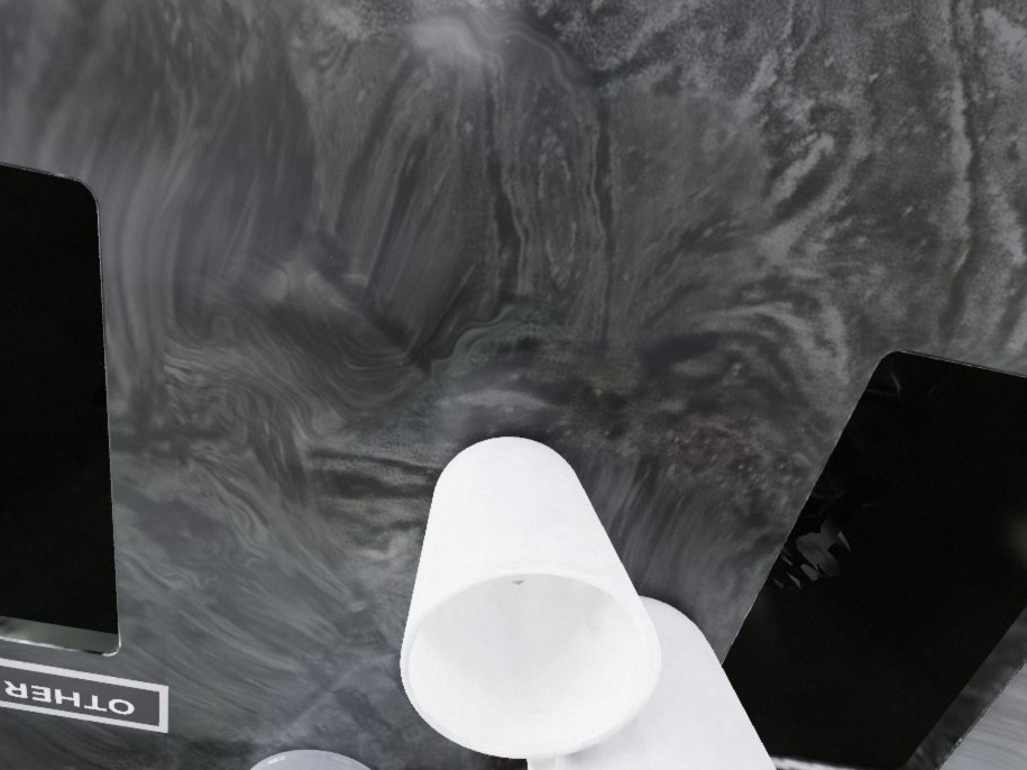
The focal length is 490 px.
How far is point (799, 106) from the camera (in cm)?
16.1
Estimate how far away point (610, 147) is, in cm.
16.6
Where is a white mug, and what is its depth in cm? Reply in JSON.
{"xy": [550, 611], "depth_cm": 18.8}
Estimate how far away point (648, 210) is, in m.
0.173
